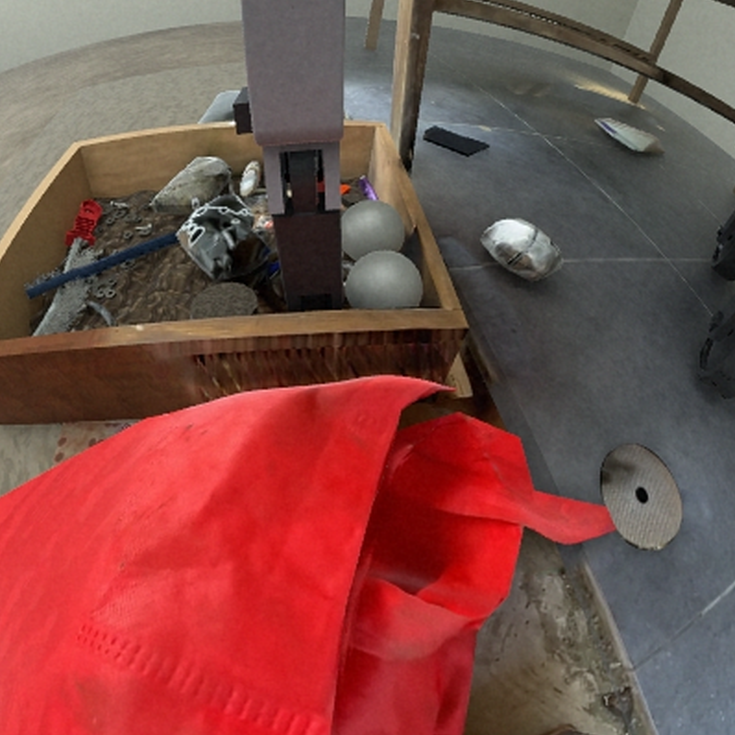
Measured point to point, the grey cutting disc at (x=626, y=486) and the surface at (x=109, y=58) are 181.7 cm apart.
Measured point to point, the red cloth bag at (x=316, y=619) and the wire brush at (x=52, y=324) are 37.1 cm apart.
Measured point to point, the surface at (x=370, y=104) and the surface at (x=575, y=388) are 68.7 cm apart.
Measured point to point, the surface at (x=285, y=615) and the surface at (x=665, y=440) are 39.8 cm apart.
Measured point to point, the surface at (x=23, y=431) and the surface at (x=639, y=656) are 55.7 cm apart.
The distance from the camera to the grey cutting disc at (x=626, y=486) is 31.2 cm.
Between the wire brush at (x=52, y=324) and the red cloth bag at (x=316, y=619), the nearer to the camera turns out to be the red cloth bag.
